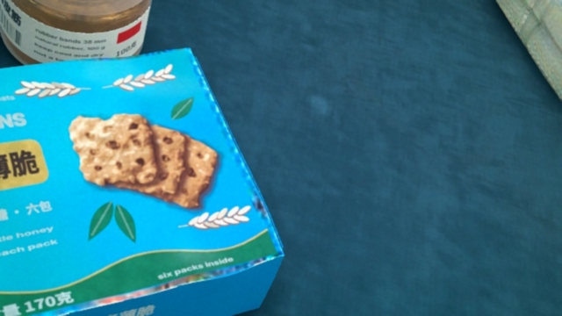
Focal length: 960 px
Q: depth from camera for the spot at (95, 269)
Roughly is fine.
A: about 0.41 metres
Q: What depth does the camera see the spot at (53, 114) at? Roughly is fine.
A: about 0.45 metres
Q: Please report the distance between the lens and the spot at (35, 146). Roughly is fine.
A: about 0.44 metres
Q: Compute the depth of the spot at (108, 276) in camera coordinates. Roughly is fine.
A: about 0.41 metres
Q: Check: the spot at (127, 70) nearer than 0.7 metres to camera? Return a boolean.
A: true
